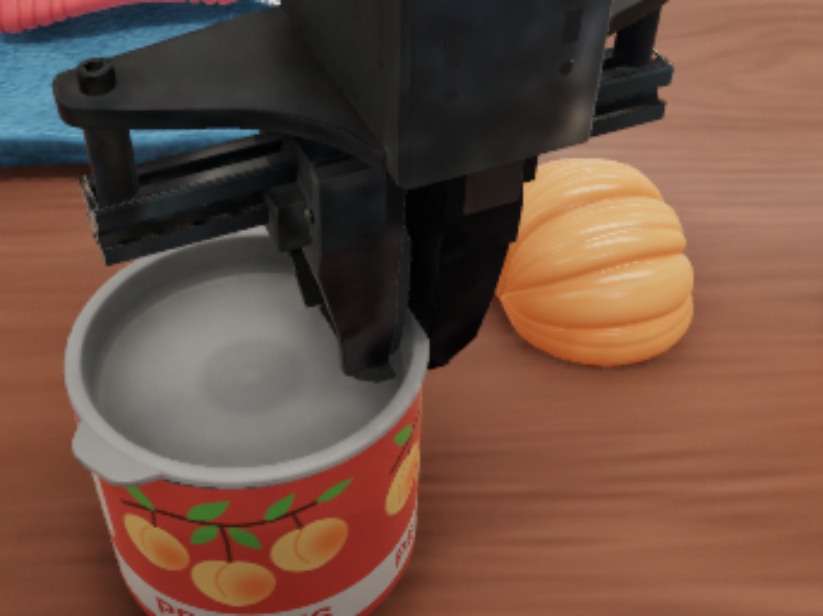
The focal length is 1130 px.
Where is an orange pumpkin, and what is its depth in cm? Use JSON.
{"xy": [617, 276], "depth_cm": 26.5}
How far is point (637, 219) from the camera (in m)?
0.268
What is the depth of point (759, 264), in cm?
30.0
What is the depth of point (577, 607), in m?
0.231
